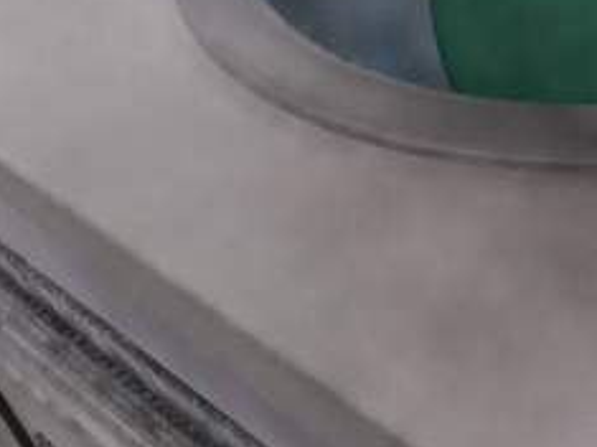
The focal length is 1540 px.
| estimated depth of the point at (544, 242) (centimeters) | 16.6 |
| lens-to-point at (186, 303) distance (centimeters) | 17.9 |
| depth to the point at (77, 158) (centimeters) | 20.4 |
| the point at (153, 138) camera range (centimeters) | 20.2 |
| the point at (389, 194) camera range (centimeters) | 18.0 |
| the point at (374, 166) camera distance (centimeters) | 18.4 |
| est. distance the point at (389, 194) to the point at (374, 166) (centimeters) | 0.6 |
